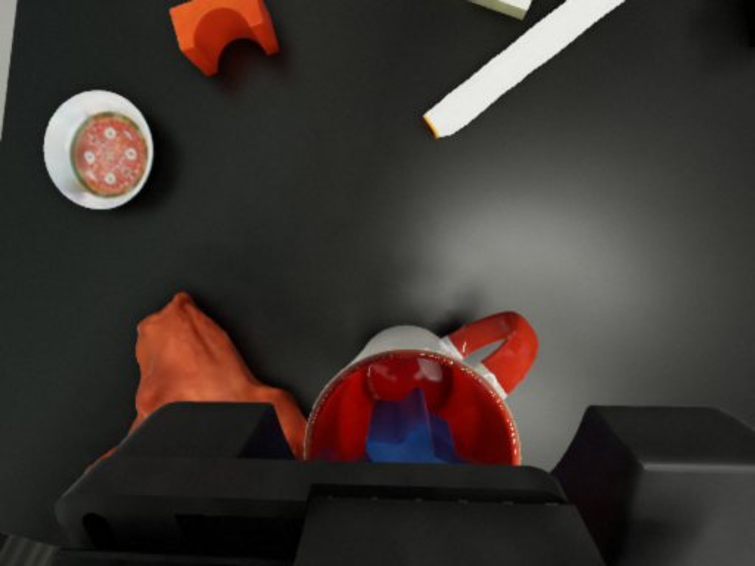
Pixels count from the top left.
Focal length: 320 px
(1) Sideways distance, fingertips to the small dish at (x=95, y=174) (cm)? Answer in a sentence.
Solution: The side offset from the fingertips to the small dish at (x=95, y=174) works out to 24.6cm left.
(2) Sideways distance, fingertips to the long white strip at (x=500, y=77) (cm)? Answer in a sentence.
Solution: The side offset from the fingertips to the long white strip at (x=500, y=77) works out to 6.1cm right.
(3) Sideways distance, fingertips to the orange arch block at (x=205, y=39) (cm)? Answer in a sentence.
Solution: The side offset from the fingertips to the orange arch block at (x=205, y=39) works out to 14.7cm left.
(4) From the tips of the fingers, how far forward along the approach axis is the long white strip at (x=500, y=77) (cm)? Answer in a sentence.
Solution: Depth-wise, along the approach, the long white strip at (x=500, y=77) lies in front of the fingers by 15.8cm.
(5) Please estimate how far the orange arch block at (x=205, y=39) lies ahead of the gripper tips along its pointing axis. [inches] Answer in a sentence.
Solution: In the pointing direction, the distance still to close between the jaws and the orange arch block at (x=205, y=39) is 6.1in.
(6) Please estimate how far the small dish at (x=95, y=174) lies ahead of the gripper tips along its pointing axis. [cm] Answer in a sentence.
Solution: Looking down the gripper's axis, the fingertips are behind the small dish at (x=95, y=174) by 14.1cm.
